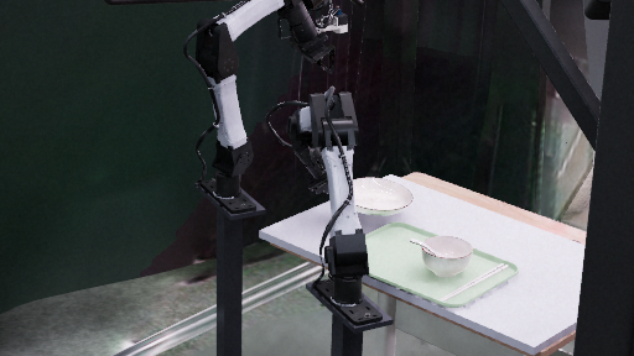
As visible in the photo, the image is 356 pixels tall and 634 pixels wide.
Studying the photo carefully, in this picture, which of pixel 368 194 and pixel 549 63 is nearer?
pixel 549 63

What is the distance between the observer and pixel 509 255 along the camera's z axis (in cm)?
342.1

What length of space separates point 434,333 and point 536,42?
2090 mm

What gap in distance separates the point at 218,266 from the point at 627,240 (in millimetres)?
2053

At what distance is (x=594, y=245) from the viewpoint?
1.831m

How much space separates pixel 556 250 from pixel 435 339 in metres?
0.536

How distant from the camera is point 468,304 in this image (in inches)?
125.50

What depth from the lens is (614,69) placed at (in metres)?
1.739

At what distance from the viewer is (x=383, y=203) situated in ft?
11.695

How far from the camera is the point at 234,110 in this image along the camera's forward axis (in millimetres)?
3545

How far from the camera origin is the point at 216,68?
11.311 ft

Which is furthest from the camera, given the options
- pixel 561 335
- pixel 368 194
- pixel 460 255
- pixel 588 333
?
pixel 368 194

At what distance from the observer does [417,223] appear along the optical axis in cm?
357.2

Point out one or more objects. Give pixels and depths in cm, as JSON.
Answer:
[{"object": "cream plate", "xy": [386, 200], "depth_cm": 358.1}, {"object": "cream bowl", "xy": [440, 265], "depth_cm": 325.3}]

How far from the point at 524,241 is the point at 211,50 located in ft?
2.889

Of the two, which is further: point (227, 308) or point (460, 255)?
point (227, 308)

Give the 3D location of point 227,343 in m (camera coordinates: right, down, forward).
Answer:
(-0.235, 0.432, 3.799)

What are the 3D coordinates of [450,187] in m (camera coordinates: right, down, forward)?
(0.351, 0.024, 3.833)
